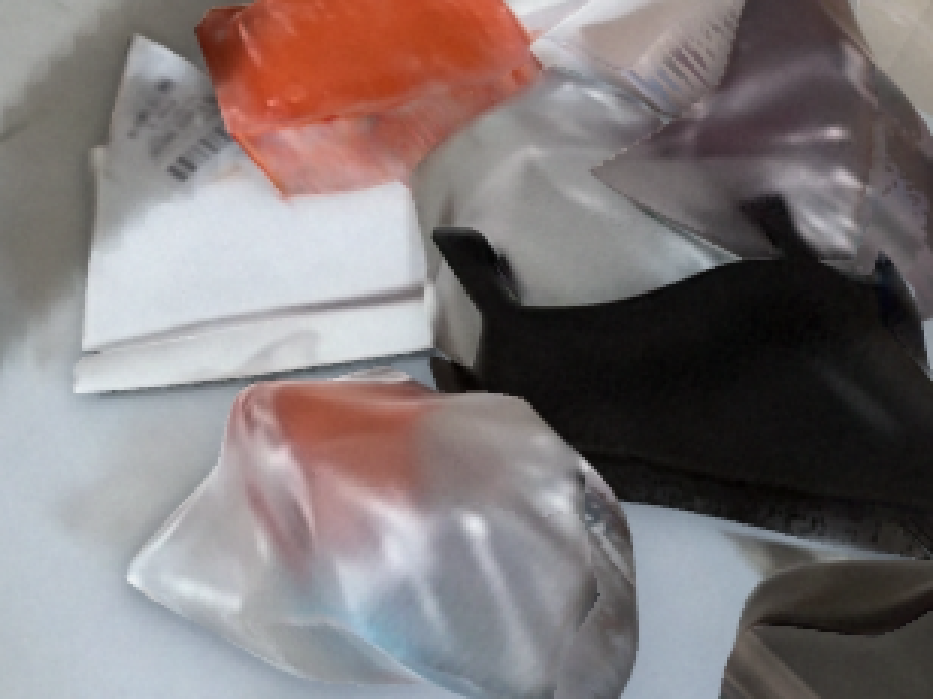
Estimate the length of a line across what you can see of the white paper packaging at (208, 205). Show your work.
True span: about 16.5 cm
Edges: (91, 215), (411, 190)
Span in pixels = sqrt((411 - 91)^2 + (215 - 190)^2) = 321 px
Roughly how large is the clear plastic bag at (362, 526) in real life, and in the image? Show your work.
True span: about 18.3 cm
Edges: (197, 487), (636, 591)
Span in pixels = sqrt((636 - 197)^2 + (591 - 487)^2) = 451 px
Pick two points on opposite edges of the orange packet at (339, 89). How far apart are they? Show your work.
True span: about 17.4 cm
Edges: (218, 101), (539, 71)
Span in pixels = sqrt((539 - 218)^2 + (101 - 71)^2) = 322 px
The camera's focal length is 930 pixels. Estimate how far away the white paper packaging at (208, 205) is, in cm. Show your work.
Depth = focal length * true span / span in pixels = 930 * 16.5 / 321 = 47.8 cm
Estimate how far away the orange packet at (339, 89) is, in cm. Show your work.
Depth = focal length * true span / span in pixels = 930 * 17.4 / 322 = 50.3 cm
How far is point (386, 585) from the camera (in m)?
0.330
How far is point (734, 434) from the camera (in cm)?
42.5
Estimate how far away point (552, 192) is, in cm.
46.1
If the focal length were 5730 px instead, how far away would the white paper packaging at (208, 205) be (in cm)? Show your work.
Depth = focal length * true span / span in pixels = 5730 * 16.5 / 321 = 294.5 cm
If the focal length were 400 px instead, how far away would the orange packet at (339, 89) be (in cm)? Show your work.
Depth = focal length * true span / span in pixels = 400 * 17.4 / 322 = 21.6 cm
